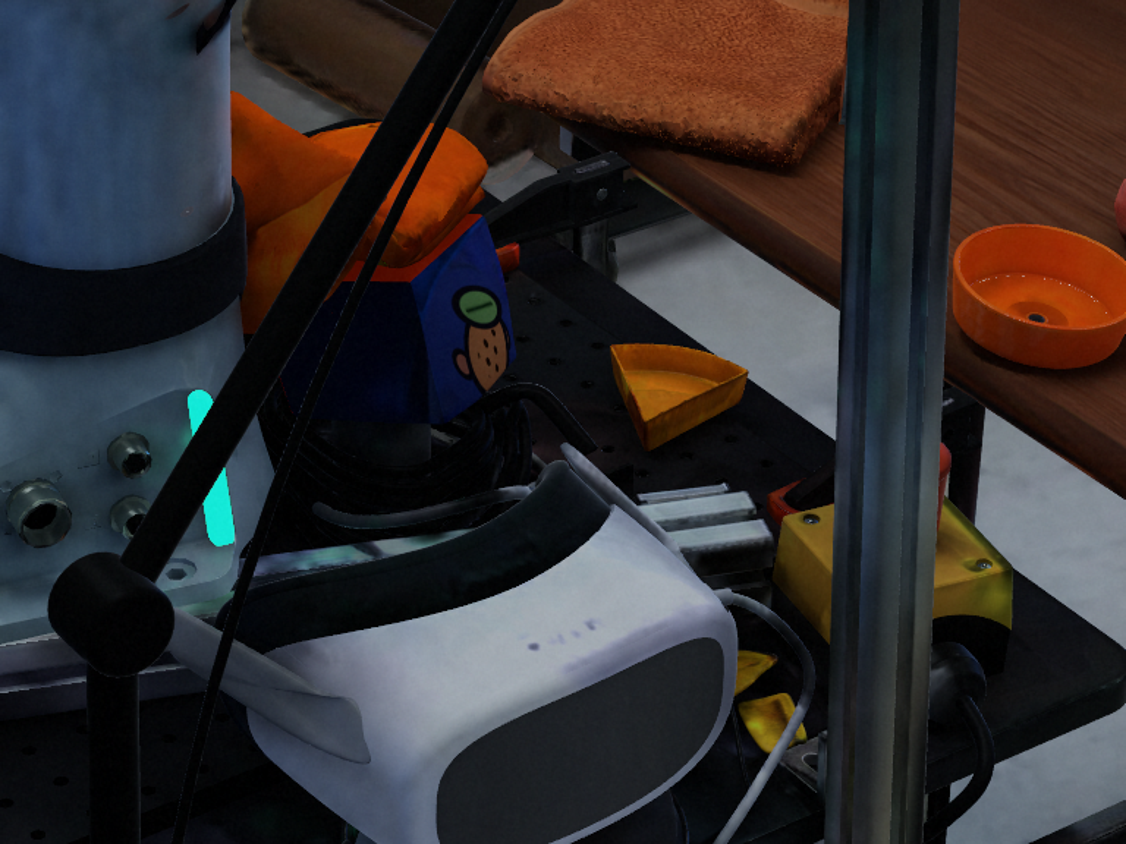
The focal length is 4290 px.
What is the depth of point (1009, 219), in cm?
210.5
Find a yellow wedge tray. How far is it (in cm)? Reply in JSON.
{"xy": [670, 403], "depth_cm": 195.7}
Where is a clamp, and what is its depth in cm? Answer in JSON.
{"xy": [590, 185], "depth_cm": 208.0}
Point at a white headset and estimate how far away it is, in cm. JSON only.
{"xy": [453, 693], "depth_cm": 158.3}
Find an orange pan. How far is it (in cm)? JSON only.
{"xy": [1019, 287], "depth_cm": 203.0}
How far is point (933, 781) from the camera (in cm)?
176.4
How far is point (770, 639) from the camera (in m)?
1.830
